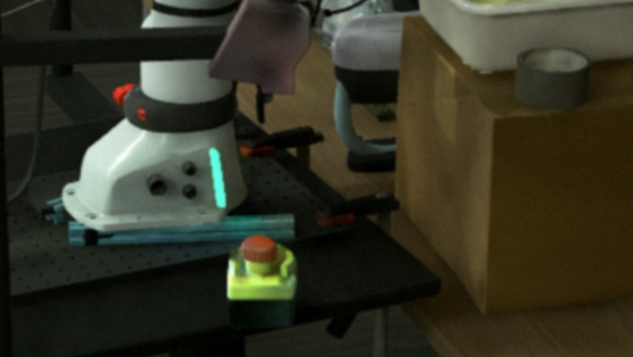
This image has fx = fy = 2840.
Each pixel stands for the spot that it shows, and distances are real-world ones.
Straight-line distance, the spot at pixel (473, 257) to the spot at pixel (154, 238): 0.4 metres.
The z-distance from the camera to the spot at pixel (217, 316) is 3.3 metres.
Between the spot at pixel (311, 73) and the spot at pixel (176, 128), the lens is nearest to the spot at pixel (176, 128).
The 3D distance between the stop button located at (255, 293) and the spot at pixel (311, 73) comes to 1.0 metres.
